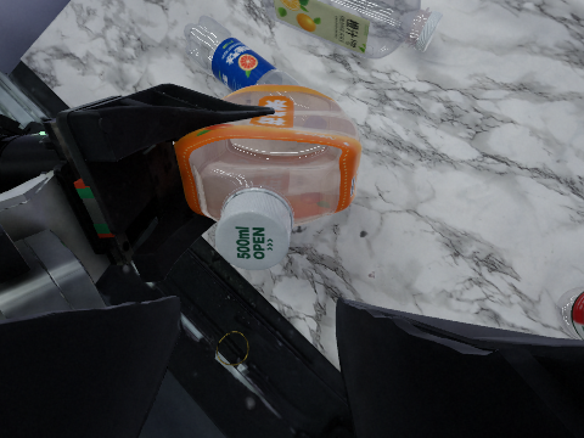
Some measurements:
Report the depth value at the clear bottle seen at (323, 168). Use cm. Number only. 13.8
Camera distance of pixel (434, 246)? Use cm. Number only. 33.0
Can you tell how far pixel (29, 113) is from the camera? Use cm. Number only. 48.9
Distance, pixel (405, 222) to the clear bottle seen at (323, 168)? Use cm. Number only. 23.7
